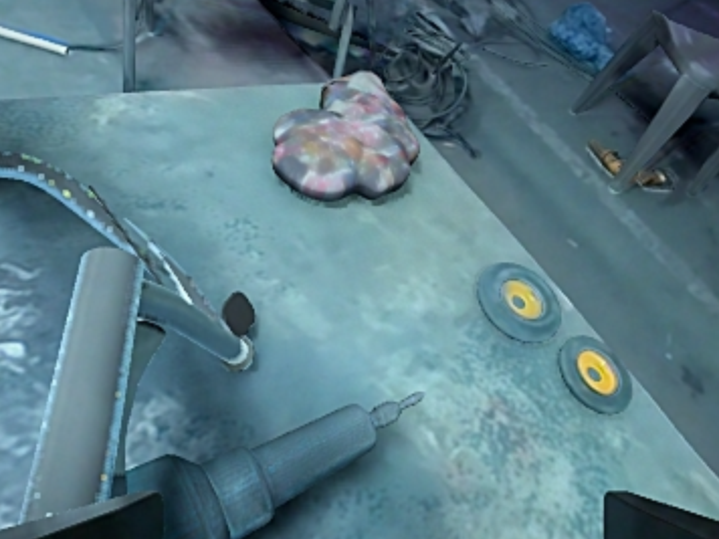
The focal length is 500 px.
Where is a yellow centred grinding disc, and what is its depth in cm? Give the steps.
Position in the image: (538, 313)
Opposite edges: (485, 268), (553, 336)
Size in the image = sqrt((553 - 485)^2 + (336 - 268)^2) = 96 px
Actual size: about 9.6 cm
Depth = focal length * actual size / size in the image = 500 * 9.6 / 96 = 50.0 cm
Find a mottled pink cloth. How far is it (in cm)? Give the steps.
Position in the image: (340, 146)
Opposite edges: (315, 109), (379, 197)
Size in the image = sqrt((379 - 315)^2 + (197 - 109)^2) = 109 px
Actual size: about 10.9 cm
Depth = focal length * actual size / size in the image = 500 * 10.9 / 109 = 50.0 cm
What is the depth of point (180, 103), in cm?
49.4
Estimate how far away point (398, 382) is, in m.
0.414
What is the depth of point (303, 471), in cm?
29.5
